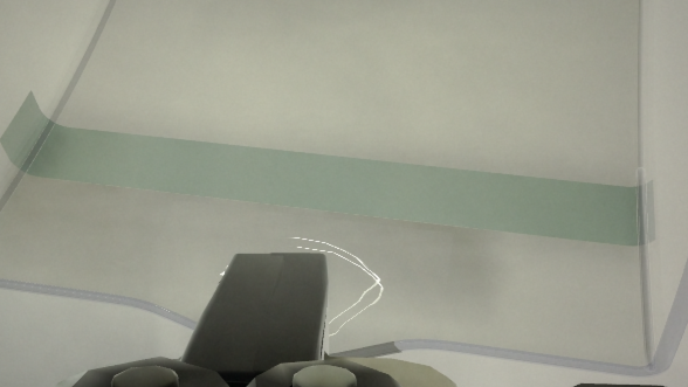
**How much distance separates the camera from pixel (321, 303)?
a) 64 cm b) 9 cm c) 17 cm d) 33 cm**
b

**Camera-to-pixel (513, 382) range?
a) 12 cm b) 7 cm c) 5 cm d) 18 cm**
d

**From the camera, how far is pixel (414, 378)?
a) 56 cm b) 8 cm c) 29 cm d) 15 cm**
b

**Which is at less depth: pixel (231, 296) or pixel (66, 359)?
a) pixel (231, 296) b) pixel (66, 359)**
a

**Please estimate how far pixel (231, 296) lies from pixel (75, 359).
a) 11 cm b) 24 cm**
a

